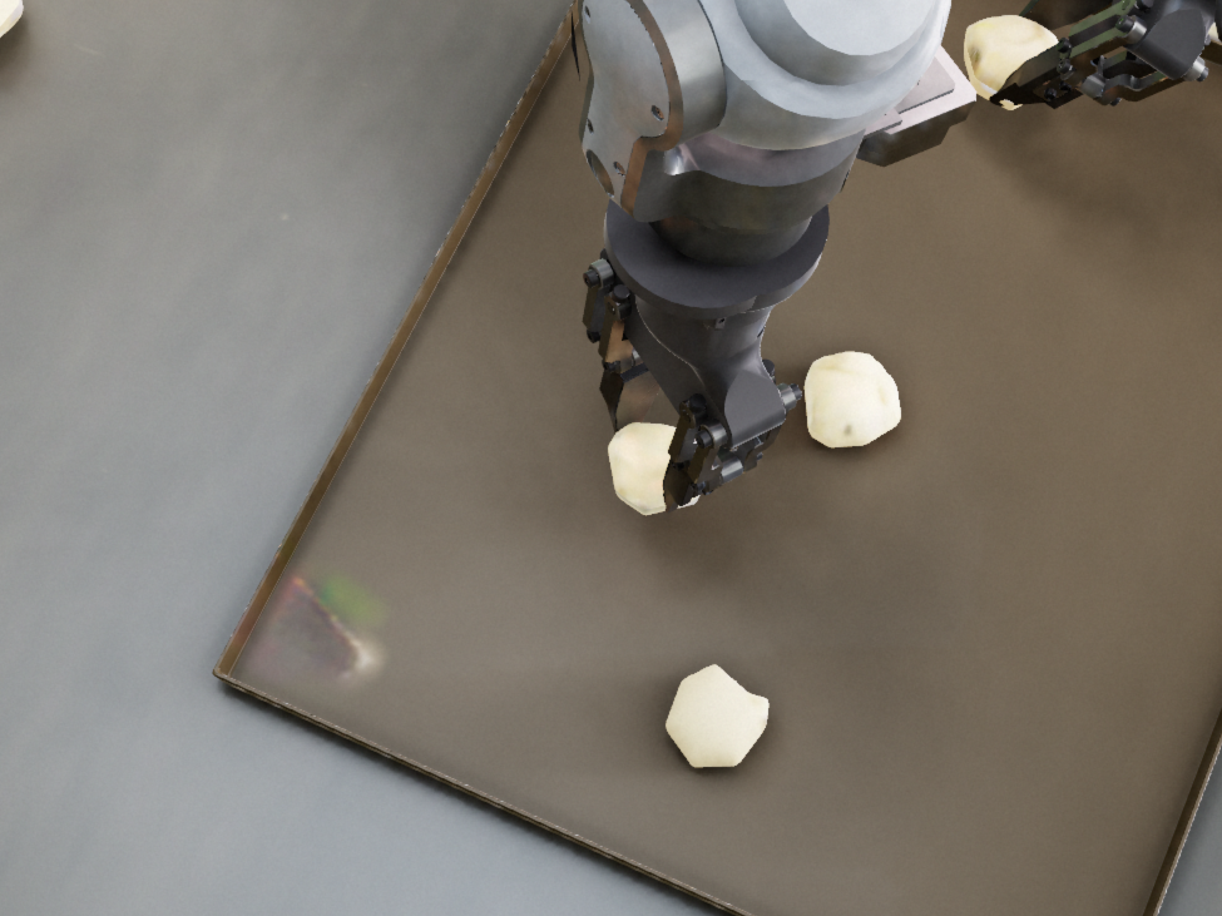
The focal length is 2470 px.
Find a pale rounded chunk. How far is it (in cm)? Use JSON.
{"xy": [839, 394], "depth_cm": 104.1}
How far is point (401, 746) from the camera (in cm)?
100.8
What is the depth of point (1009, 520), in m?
1.048
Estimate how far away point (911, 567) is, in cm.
103.9
